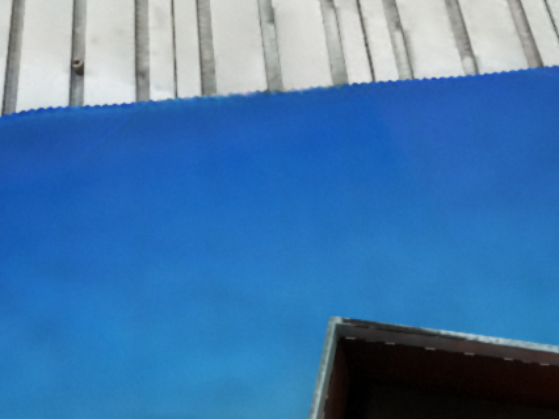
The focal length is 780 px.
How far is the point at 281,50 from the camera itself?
49.5 cm

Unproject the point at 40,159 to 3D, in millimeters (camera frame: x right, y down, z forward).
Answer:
(-134, -28, 472)

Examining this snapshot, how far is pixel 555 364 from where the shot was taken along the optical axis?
0.977 ft

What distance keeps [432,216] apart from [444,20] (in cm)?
14.7

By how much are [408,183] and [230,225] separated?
0.101 meters

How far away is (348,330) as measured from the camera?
0.311m

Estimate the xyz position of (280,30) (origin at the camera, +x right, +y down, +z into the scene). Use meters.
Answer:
(0.002, -0.113, 0.504)

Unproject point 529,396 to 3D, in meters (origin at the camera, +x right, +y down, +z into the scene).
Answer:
(0.112, 0.084, 0.335)

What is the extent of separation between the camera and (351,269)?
1.324 feet

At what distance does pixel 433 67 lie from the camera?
1.547 feet

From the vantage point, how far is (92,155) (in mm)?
468

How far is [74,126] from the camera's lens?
1.571 ft

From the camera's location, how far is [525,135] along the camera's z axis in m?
0.434

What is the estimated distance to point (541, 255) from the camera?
39.1 centimetres

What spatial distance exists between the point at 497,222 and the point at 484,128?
0.064m
